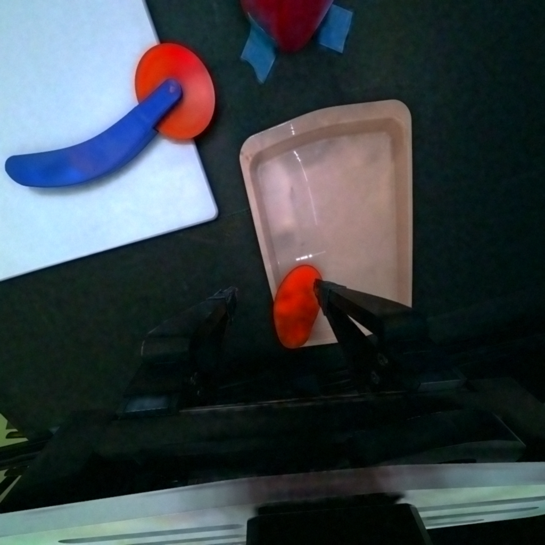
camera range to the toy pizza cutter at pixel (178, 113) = 14 cm
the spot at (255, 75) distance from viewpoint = 15 cm
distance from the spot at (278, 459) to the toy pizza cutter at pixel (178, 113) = 22 cm
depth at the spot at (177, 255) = 19 cm
